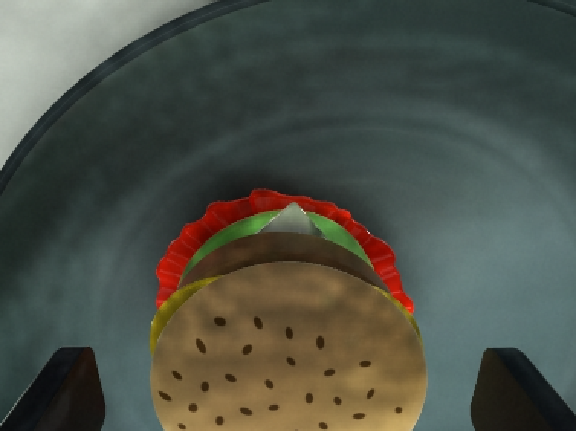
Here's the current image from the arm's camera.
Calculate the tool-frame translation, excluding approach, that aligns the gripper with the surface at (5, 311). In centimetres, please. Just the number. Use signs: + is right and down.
[-9.0, +1.0]
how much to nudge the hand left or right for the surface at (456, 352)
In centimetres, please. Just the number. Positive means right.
+6.8
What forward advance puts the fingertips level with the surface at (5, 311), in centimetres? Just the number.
2.9
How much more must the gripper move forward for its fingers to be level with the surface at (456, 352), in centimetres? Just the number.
4.2
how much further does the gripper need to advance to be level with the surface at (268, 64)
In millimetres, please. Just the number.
39
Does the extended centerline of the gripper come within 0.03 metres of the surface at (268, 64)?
No.
